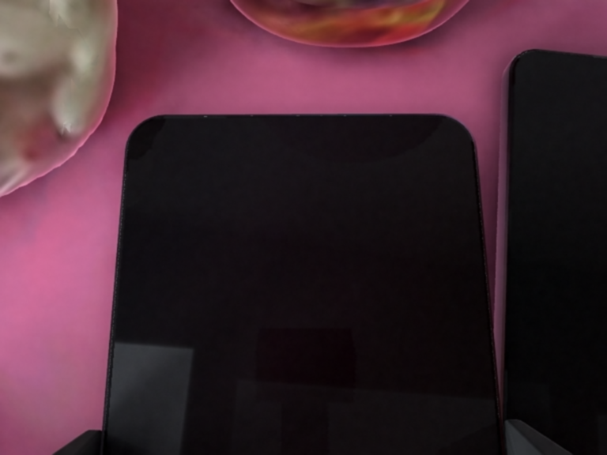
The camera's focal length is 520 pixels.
The distance between the camera and point (28, 127) comes out to 0.112 meters.
From the camera's viewpoint, the closer of point (307, 308) and point (295, 23) is point (307, 308).
From the viewpoint of this photo, point (299, 28) is 0.142 meters away.
Of point (99, 435) and point (252, 11), the lower depth value goes to point (99, 435).
Relative to the camera, point (254, 299) sits at a depth of 0.109 meters.
Taking depth into account, point (252, 11) and point (295, 23) are 0.014 meters apart.
